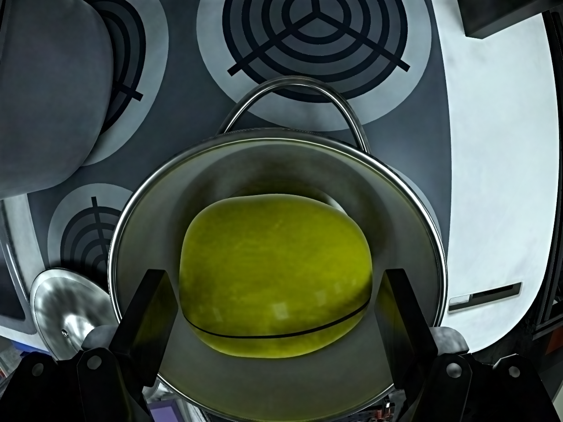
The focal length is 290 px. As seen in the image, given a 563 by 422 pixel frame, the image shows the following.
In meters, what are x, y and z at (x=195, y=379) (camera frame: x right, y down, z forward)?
(-0.039, 0.076, 0.113)

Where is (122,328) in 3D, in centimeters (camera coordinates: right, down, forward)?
(-4.6, 3.4, 7.1)

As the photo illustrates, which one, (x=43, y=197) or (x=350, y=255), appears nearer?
(x=350, y=255)

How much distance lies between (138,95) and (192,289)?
4.18 inches

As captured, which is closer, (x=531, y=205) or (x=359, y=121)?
(x=359, y=121)

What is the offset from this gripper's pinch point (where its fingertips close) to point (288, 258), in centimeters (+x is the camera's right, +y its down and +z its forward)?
(0.5, -1.1, -2.8)

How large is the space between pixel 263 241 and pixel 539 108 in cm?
17.7

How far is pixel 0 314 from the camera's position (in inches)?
6.79

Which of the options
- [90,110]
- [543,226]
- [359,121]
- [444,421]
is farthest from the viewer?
[543,226]

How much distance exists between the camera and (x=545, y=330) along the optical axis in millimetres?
197

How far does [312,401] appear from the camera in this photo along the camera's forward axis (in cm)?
11.2

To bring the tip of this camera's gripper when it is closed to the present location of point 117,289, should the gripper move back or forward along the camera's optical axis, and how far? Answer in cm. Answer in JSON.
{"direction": "back", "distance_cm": 1.8}

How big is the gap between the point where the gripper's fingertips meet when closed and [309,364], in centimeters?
6.5

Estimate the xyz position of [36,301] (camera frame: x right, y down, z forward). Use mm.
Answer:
(-182, 68, 155)

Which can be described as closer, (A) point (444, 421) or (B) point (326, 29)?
(A) point (444, 421)

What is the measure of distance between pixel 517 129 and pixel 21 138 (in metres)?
0.236

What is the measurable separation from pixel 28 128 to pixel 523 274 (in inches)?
10.72

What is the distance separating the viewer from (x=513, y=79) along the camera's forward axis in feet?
0.377

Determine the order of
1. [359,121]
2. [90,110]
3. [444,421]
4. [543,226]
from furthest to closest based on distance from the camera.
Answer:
[543,226], [90,110], [359,121], [444,421]

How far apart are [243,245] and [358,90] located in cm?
9.1

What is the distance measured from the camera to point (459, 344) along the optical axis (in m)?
0.066

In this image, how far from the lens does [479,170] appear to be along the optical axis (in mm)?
129

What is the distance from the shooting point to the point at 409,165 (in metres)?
0.130

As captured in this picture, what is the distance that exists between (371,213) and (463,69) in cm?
9.1

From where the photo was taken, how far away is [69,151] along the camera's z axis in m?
0.112

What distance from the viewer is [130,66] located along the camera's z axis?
0.125m

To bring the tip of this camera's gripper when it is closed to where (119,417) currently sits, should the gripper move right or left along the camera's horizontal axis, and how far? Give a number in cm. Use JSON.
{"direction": "left", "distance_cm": 3.2}
